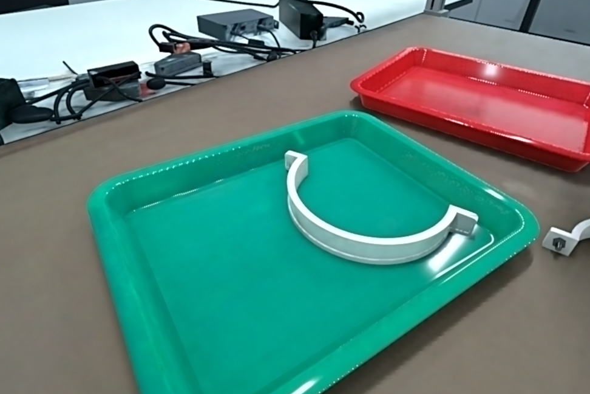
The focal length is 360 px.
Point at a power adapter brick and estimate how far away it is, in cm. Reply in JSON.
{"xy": [294, 14], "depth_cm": 83.6}
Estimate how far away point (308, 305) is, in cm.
27.6
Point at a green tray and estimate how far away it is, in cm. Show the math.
Position in the image: (238, 255)
Endpoints: (122, 331), (530, 212)
Apparent span = √((530 − 122)² + (331 − 212)²) = 425 px
Real span ≈ 33.5 cm
Distance from the camera = focal length × real span ÷ apparent span = 360 × 33.5 ÷ 425 = 28.4 cm
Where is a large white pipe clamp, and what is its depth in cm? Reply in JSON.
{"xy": [342, 248], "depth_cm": 31.0}
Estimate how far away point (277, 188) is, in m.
0.387
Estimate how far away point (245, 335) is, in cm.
25.5
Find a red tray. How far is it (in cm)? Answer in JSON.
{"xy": [490, 89], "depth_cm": 61.2}
